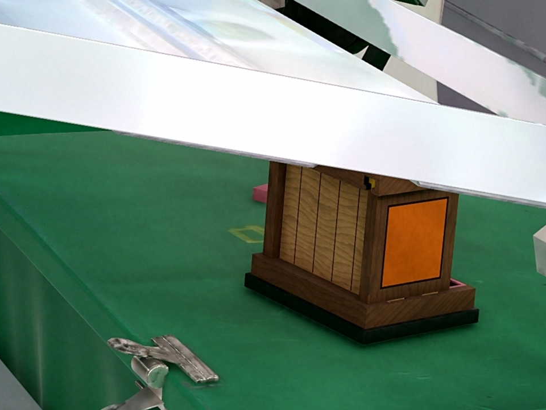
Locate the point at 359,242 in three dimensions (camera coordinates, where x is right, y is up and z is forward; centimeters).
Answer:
(5.6, -2.4, 140.3)

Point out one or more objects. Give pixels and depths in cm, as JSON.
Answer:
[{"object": "silver bulldog clip", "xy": [151, 369], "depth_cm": 132.0}]

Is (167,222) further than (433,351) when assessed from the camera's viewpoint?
Yes

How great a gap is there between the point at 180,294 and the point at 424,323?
0.169 m

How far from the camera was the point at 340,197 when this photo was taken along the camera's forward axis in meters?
1.414

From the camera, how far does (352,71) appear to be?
3.216 feet

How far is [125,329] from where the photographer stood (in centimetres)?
139.5

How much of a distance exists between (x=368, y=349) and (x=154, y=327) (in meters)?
0.138

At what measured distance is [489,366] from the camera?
1.377 m

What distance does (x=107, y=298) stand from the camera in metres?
1.447

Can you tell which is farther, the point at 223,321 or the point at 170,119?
the point at 223,321

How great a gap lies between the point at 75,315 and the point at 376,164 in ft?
2.590

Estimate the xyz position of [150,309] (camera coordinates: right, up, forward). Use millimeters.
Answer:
(-80, -69, 1433)

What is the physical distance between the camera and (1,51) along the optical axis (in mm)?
675

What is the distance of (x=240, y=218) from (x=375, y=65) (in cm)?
16.1

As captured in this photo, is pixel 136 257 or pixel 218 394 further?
pixel 136 257

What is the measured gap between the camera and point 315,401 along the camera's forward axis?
4.253 ft

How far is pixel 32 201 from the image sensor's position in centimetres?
165.0
